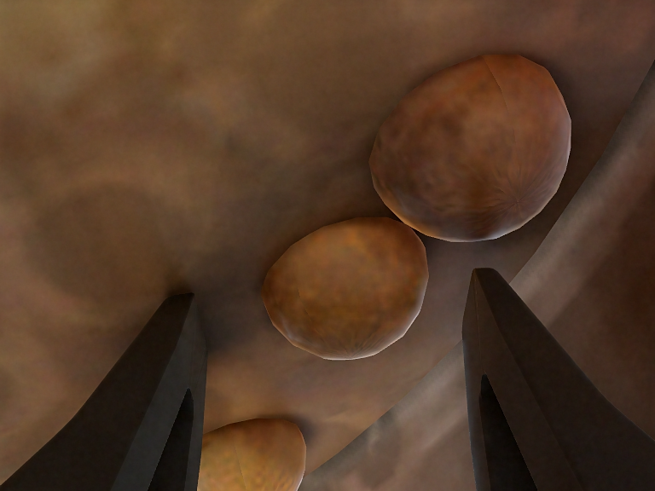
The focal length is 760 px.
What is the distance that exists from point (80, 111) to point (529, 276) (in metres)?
0.083

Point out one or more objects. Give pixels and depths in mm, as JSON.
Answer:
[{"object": "fish ball", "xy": [310, 302], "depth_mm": 104}]

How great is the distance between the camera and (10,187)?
0.271 feet

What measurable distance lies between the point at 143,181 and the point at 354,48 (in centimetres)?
2.8

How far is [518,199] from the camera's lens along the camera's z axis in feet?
0.297

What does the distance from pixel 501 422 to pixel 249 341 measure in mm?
41

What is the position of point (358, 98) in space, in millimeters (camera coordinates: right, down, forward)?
(4, -17, 89)

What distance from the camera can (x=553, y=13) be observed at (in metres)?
0.089

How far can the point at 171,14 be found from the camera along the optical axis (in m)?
0.073

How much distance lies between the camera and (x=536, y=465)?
0.079 meters

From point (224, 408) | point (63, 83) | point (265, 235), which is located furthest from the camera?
point (224, 408)

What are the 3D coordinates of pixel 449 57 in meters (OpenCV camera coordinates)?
(0.014, -0.022, 0.089)

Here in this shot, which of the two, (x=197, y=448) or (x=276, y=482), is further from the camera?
(x=276, y=482)

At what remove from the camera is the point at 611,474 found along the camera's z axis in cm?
6.8

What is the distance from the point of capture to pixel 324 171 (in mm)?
96

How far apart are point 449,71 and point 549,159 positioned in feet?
0.052

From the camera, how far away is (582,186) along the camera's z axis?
4.76 inches

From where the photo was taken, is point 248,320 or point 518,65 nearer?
point 518,65
